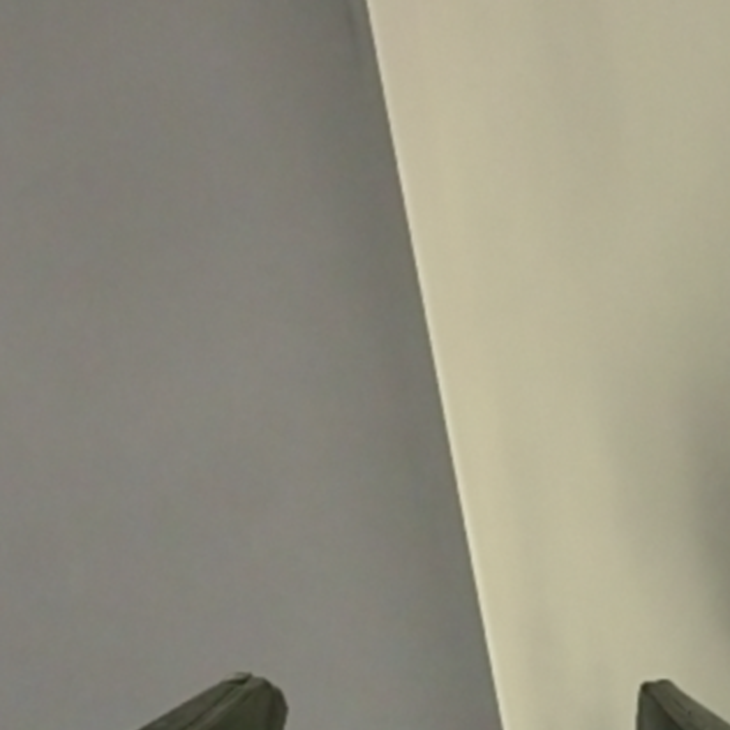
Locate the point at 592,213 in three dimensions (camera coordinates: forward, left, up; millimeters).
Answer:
(169, -49, 32)

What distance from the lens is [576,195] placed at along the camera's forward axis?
0.579 ft

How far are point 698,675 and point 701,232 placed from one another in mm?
93

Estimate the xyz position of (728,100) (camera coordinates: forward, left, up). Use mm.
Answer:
(114, -53, 38)

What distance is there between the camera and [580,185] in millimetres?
173

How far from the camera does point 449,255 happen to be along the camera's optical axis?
0.309 metres

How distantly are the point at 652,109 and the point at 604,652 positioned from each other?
0.487 feet

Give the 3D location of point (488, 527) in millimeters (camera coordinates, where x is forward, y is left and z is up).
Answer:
(337, -54, -71)

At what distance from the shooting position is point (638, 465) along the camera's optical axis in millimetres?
167

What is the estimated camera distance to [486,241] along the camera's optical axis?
25.5 centimetres

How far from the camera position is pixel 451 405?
1.193ft

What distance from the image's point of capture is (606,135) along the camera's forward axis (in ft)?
0.513

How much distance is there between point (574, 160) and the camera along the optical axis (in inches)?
6.87

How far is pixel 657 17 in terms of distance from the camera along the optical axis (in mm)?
131
